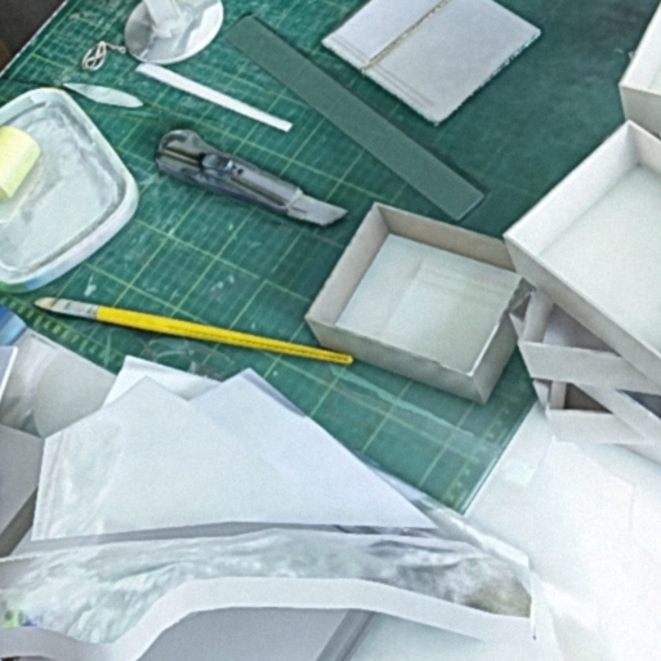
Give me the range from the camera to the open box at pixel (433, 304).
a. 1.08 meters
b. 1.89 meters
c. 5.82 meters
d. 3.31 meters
a
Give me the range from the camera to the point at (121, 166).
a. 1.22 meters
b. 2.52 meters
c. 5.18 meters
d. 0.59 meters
a
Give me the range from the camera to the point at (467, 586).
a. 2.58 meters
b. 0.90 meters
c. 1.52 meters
b
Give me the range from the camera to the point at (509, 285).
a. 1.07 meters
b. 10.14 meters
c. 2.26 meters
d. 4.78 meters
a
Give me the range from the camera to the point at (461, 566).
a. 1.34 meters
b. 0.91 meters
b
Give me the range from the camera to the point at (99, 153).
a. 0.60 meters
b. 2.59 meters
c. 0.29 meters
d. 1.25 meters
d
